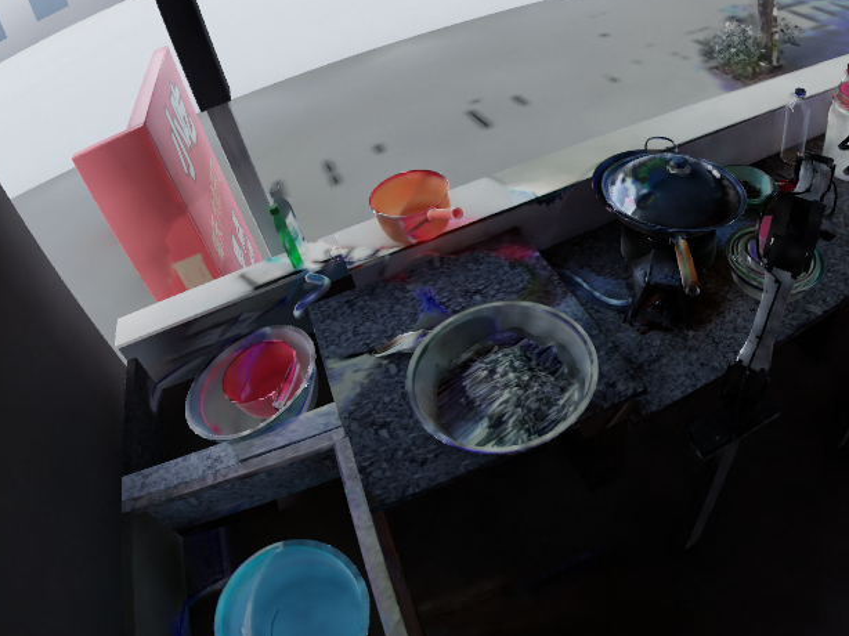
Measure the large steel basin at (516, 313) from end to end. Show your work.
True size ≈ 35.0 cm
Edges: (406, 397), (597, 359)
Size in pixels = √((597 - 406)² + (397 - 359)²) = 195 px
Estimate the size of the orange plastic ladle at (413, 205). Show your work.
True size ≈ 18.8 cm
Edges: (379, 223), (449, 188)
Size in pixels = √((449 - 379)² + (223 - 188)²) = 78 px
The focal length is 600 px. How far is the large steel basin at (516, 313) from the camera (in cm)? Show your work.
Depth = focal length × true size / size in pixels = 600 × 35.0 / 195 = 107.7 cm
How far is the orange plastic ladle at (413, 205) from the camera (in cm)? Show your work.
Depth = focal length × true size / size in pixels = 600 × 18.8 / 78 = 144.6 cm
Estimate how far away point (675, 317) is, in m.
1.268
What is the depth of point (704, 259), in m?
1.358
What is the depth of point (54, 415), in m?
0.978
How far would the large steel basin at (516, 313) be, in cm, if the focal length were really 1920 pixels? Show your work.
Depth = focal length × true size / size in pixels = 1920 × 35.0 / 195 = 344.6 cm
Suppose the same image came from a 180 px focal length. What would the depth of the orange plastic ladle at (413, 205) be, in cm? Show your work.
Depth = focal length × true size / size in pixels = 180 × 18.8 / 78 = 43.4 cm
